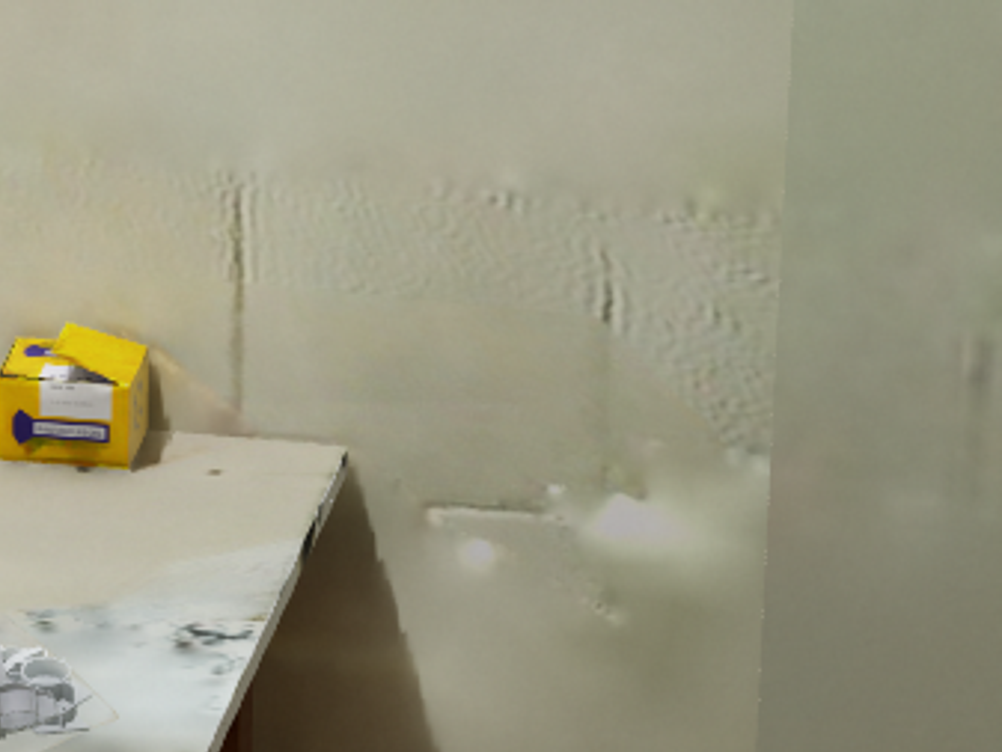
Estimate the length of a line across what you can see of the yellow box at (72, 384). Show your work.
True size ≈ 7.8 cm
Edge pixels: (72, 324), (72, 466)
Size in the image = 466 − 324 = 142 px
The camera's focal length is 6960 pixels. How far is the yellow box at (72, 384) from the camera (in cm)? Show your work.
Distance = focal length × true size ÷ size in the image = 6960 × 7.8 ÷ 142 = 382.3 cm
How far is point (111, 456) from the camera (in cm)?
383.5
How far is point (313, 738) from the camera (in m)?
3.948
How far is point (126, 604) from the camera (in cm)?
367.4
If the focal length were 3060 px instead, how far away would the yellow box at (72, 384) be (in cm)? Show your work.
Distance = focal length × true size ÷ size in the image = 3060 × 7.8 ÷ 142 = 168.1 cm
